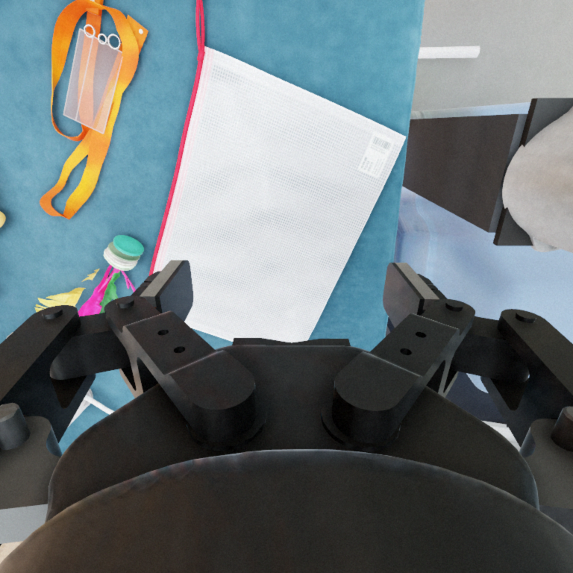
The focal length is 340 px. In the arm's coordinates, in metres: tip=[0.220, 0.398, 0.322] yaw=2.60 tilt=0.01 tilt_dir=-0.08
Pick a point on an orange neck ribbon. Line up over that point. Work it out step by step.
Orange neck ribbon: at (133, 45)
Where the gripper would land: (289, 182)
Gap right in the image ~ -0.165 m
Gap up in the image ~ 0.136 m
Image right, in the arm's axes = (cos(yaw), sin(yaw)) = (cos(2.60), sin(2.60)) = (-0.857, 0.516)
Image up, in the arm's axes = (-sin(yaw), cos(yaw)) = (-0.516, -0.857)
Move = gap right * image right + gap up * image up = -0.165 * (-0.857, 0.516) + 0.136 * (-0.516, -0.857) = (0.071, -0.202) m
Target = tip + move = (0.220, 0.398) + (0.071, -0.202) = (0.291, 0.196) m
Distance to move = sqrt(0.071**2 + (-0.202)**2) = 0.214 m
Lined up already (within 0.02 m)? 0.214 >= 0.02, so no
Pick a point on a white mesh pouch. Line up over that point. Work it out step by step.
White mesh pouch: at (252, 187)
Where the gripper would land: (289, 182)
Gap right in the image ~ -0.045 m
Gap up in the image ~ -0.007 m
Image right, in the arm's axes = (cos(yaw), sin(yaw)) = (cos(2.60), sin(2.60)) = (-0.857, 0.516)
Image up, in the arm's axes = (-sin(yaw), cos(yaw)) = (-0.516, -0.857)
Move = gap right * image right + gap up * image up = -0.045 * (-0.857, 0.516) + (-0.007) * (-0.516, -0.857) = (0.042, -0.017) m
Target = tip + move = (0.220, 0.398) + (0.042, -0.017) = (0.262, 0.381) m
Distance to move = sqrt(0.042**2 + (-0.017)**2) = 0.045 m
Lined up already (within 0.02 m)? 0.045 >= 0.02, so no
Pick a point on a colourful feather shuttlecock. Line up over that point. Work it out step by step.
Colourful feather shuttlecock: at (124, 260)
Where the gripper would land: (289, 182)
Gap right in the image ~ -0.206 m
Gap up in the image ~ -0.092 m
Image right, in the arm's axes = (cos(yaw), sin(yaw)) = (cos(2.60), sin(2.60)) = (-0.857, 0.516)
Image up, in the arm's axes = (-sin(yaw), cos(yaw)) = (-0.516, -0.857)
Move = gap right * image right + gap up * image up = -0.206 * (-0.857, 0.516) + (-0.092) * (-0.516, -0.857) = (0.224, -0.027) m
Target = tip + move = (0.220, 0.398) + (0.224, -0.027) = (0.444, 0.371) m
Distance to move = sqrt(0.224**2 + (-0.027)**2) = 0.226 m
Lined up already (within 0.02 m)? 0.226 >= 0.02, so no
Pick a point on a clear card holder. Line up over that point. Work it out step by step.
Clear card holder: at (83, 84)
Where the gripper would land: (289, 182)
Gap right in the image ~ -0.226 m
Gap up in the image ~ 0.101 m
Image right, in the arm's axes = (cos(yaw), sin(yaw)) = (cos(2.60), sin(2.60)) = (-0.857, 0.516)
Image up, in the arm's axes = (-sin(yaw), cos(yaw)) = (-0.516, -0.857)
Move = gap right * image right + gap up * image up = -0.226 * (-0.857, 0.516) + 0.101 * (-0.516, -0.857) = (0.142, -0.203) m
Target = tip + move = (0.220, 0.398) + (0.142, -0.203) = (0.362, 0.195) m
Distance to move = sqrt(0.142**2 + (-0.203)**2) = 0.248 m
Lined up already (within 0.02 m)? 0.248 >= 0.02, so no
